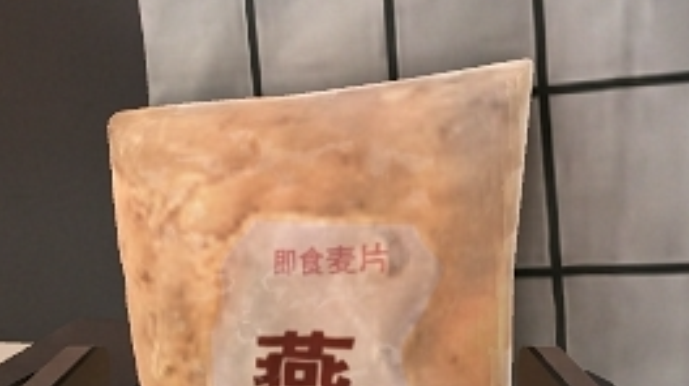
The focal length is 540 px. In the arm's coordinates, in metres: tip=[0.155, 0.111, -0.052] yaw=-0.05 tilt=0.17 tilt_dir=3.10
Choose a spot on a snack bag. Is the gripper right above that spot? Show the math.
Snack bag: at (283, 374)
Spot straight below the gripper: (323, 355)
Offset right in the image ≈ -0.010 m
Offset up in the image ≈ -0.004 m
Image right, in the arm's axes = (cos(yaw), sin(yaw)) = (cos(-0.05), sin(-0.05)) = (0.999, -0.050)
Image up, in the arm's axes = (-sin(yaw), cos(yaw)) = (0.050, 0.999)
Move = offset right · image right + offset up · image up = -0.010 · (0.999, -0.050) + (-0.004) · (0.050, 0.999) = (-0.010, -0.003) m
Target = tip + move = (0.155, 0.111) + (-0.010, -0.003) = (0.145, 0.108) m
Distance to move = √((-0.010)² + (-0.003)²) = 0.010 m
Lined up (within 0.02 m)? 0.010 < 0.02, so yes
